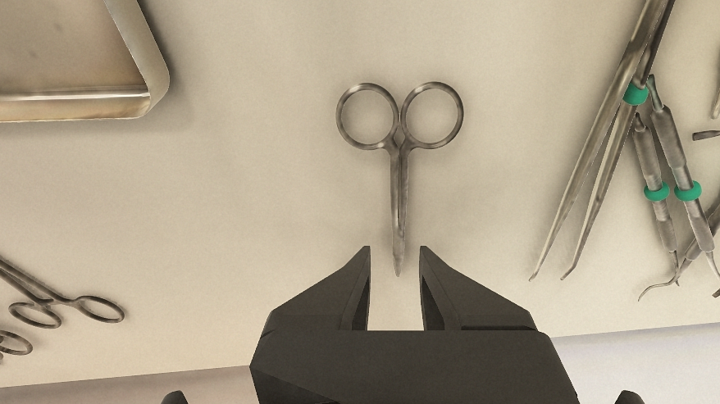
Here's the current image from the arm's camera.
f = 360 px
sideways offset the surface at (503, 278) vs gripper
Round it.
Right 0.06 m.
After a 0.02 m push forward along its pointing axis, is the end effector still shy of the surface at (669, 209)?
No.
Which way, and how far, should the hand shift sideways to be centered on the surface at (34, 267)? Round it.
Left 0.19 m.
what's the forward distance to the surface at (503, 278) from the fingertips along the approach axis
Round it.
0.02 m.
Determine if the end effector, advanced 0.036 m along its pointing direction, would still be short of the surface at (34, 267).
No.
